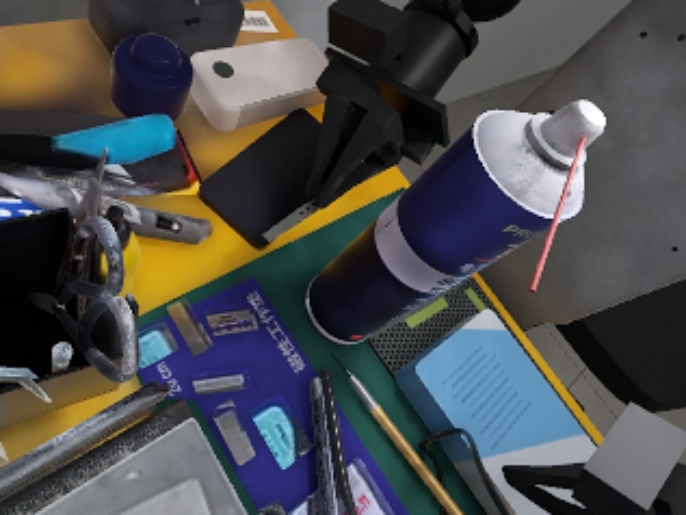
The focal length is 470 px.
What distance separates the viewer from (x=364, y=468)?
334 mm

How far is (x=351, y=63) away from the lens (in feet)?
1.131

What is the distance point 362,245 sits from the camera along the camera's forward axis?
30.8 centimetres

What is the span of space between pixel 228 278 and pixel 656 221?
0.324m

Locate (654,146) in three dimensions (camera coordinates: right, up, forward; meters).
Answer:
(0.218, 0.080, 0.370)

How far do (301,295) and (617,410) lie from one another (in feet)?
5.149

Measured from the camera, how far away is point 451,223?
0.246m

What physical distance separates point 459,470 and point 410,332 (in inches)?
4.20

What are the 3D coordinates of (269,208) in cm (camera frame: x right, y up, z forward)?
(-6.4, 4.2, 39.6)

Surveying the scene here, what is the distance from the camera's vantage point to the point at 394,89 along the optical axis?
335 millimetres

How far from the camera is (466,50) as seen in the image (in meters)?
0.365

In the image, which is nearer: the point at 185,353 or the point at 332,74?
the point at 185,353

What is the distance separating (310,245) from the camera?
0.407 meters

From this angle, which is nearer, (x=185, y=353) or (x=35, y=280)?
(x=35, y=280)

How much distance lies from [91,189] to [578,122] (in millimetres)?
201

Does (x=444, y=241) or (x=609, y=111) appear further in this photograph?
(x=609, y=111)

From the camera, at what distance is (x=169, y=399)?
0.980ft
